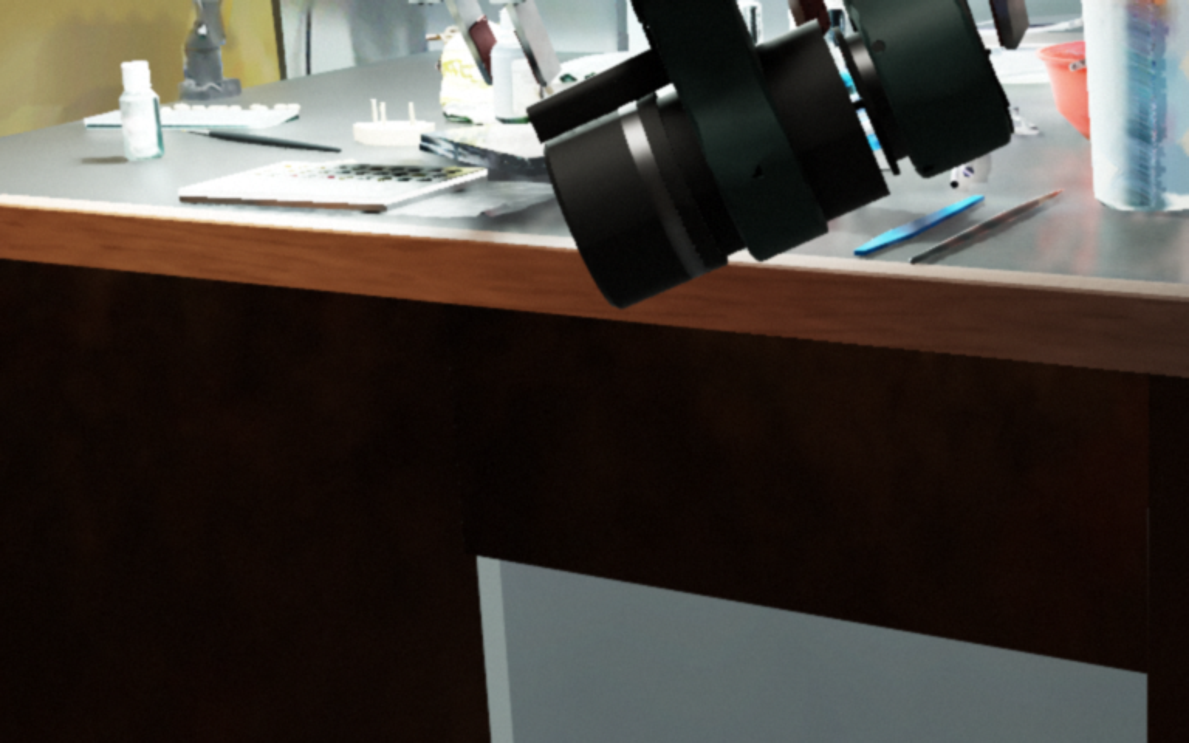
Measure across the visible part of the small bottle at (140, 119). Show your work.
Real size: about 4.4 cm
Endpoints: (137, 91), (145, 160)
Size in pixels = sqrt((145 - 137)^2 + (160 - 91)^2) = 69 px
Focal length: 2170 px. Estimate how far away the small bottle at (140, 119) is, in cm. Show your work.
Depth = focal length * real size / size in pixels = 2170 * 4.4 / 69 = 138.4 cm
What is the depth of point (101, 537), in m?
1.61
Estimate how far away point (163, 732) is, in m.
1.68
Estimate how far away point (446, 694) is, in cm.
198.1
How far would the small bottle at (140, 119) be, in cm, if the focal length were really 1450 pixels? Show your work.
Depth = focal length * real size / size in pixels = 1450 * 4.4 / 69 = 92.5 cm
